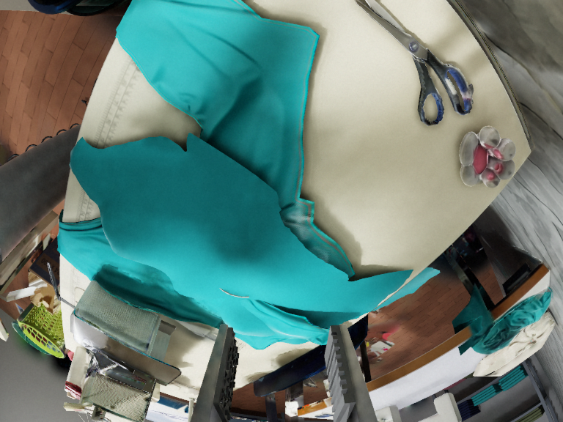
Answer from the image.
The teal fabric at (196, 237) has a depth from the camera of 30.7 cm.
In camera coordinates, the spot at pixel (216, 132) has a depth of 24.6 cm.
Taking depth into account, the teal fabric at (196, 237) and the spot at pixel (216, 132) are 13.6 cm apart.
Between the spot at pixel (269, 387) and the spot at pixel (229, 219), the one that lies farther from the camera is the spot at pixel (269, 387).
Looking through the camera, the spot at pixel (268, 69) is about 21.3 cm away.
